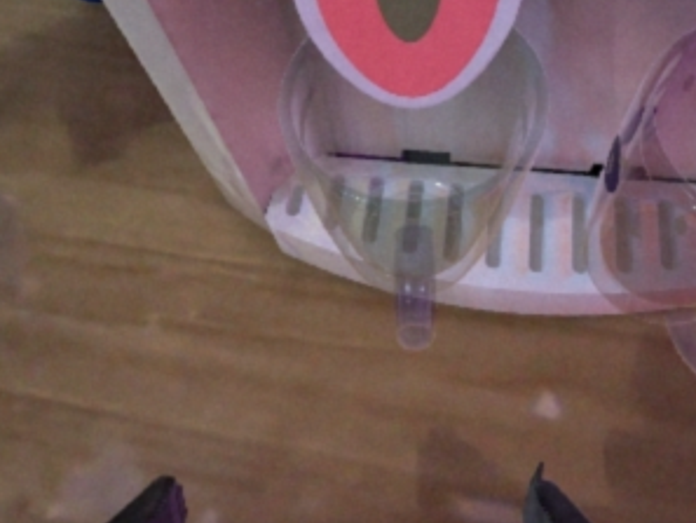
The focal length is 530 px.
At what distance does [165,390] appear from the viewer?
228 mm

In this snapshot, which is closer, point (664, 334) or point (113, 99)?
point (664, 334)

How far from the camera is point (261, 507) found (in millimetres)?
201

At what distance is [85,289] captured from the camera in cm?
25.5

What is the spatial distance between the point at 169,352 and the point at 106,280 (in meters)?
0.051

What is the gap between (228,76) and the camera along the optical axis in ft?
0.590

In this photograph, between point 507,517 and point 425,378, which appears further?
point 425,378

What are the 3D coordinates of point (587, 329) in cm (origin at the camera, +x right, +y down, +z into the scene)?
(10.3, 3.0, 22.0)

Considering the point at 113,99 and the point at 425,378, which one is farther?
the point at 113,99

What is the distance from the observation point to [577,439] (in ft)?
0.653

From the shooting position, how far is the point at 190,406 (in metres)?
0.223

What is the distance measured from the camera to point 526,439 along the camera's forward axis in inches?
7.93

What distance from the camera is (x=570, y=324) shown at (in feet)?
0.727

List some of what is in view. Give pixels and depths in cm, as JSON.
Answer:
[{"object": "clear mug", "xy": [685, 238], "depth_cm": 13.4}]

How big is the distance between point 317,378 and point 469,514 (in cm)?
8.1

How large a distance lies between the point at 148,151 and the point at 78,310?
91 millimetres

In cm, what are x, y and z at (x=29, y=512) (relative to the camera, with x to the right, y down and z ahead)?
(-12.4, 9.9, 21.0)

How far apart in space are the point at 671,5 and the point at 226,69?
0.134 meters
